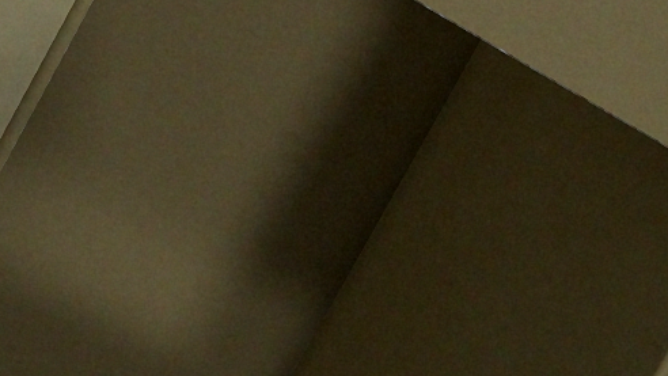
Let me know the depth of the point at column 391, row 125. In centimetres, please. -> 31.3
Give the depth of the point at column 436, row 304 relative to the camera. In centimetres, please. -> 27.1
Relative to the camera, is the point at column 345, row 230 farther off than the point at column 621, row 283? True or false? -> True
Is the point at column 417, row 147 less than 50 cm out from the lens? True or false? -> True
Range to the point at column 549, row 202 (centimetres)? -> 25.0
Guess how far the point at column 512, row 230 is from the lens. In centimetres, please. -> 25.8
